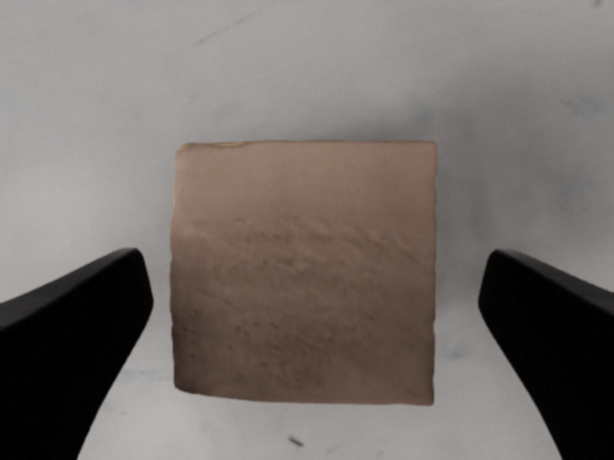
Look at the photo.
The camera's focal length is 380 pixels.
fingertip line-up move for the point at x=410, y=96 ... Right 36 millimetres, then up 46 millimetres
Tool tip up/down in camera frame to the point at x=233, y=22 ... Up
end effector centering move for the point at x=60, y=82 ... Left 97 millimetres, then up 51 millimetres
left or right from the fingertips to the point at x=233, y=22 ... Left
